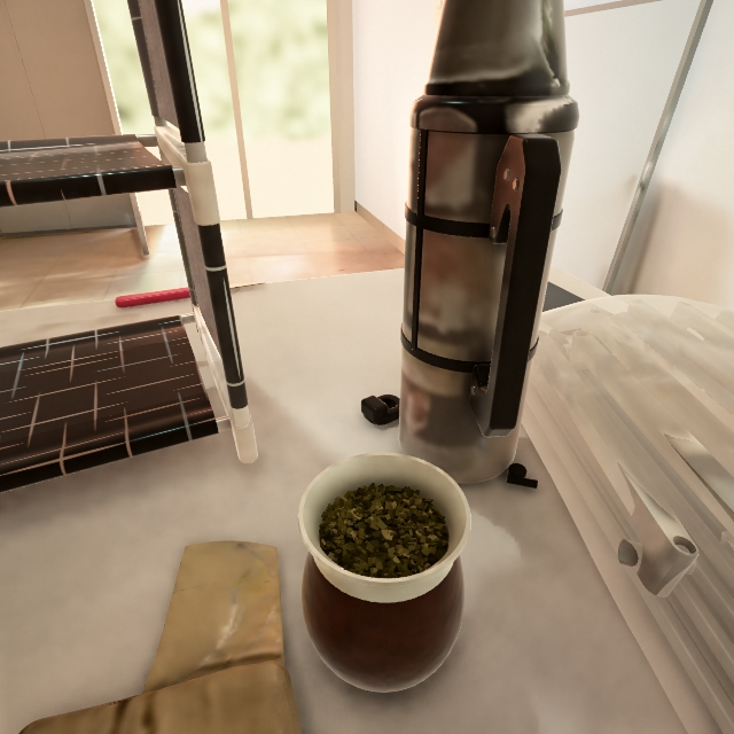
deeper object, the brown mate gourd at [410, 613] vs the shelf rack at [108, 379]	the shelf rack
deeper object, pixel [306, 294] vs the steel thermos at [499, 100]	pixel [306, 294]
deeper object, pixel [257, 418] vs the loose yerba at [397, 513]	pixel [257, 418]
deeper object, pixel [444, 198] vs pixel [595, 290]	pixel [595, 290]
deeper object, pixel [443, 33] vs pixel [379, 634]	pixel [443, 33]
